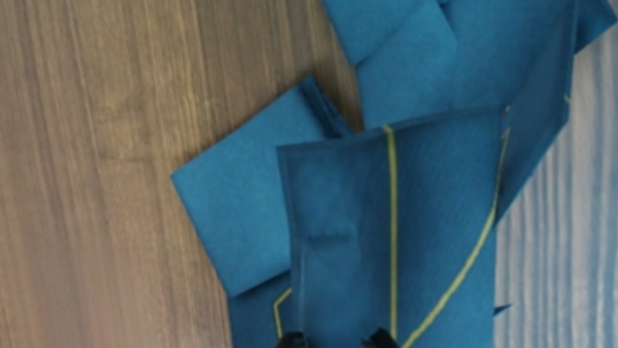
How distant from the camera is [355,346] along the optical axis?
0.281ft

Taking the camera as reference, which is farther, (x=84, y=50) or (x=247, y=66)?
(x=84, y=50)

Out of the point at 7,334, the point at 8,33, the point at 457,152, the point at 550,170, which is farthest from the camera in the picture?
the point at 7,334

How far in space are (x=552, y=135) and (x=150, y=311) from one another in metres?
0.341

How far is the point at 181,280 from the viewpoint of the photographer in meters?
0.393

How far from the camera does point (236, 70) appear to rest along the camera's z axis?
351 millimetres

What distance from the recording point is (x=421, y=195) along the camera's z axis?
0.441ft

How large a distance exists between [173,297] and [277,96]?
0.539 ft

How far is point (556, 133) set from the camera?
136 mm

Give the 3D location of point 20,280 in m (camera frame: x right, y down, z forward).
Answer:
(-0.238, 0.087, 0.467)

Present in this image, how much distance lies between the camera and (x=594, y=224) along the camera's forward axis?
10.88 inches

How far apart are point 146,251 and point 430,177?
12.14 inches

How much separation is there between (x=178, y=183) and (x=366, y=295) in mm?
285

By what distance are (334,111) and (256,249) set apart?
97 millimetres

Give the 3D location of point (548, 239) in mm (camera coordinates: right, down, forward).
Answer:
(122, 33, 286)

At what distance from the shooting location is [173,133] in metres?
0.379

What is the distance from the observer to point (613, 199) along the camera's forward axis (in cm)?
27.1

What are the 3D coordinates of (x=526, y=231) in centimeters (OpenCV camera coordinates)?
(11.2, 3.0, 29.1)

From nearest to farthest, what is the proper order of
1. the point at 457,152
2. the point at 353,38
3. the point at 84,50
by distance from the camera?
the point at 457,152 → the point at 353,38 → the point at 84,50

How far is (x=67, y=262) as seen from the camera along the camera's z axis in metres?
0.440

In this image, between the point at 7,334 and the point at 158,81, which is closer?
the point at 158,81

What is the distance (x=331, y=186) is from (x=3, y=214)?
0.444m
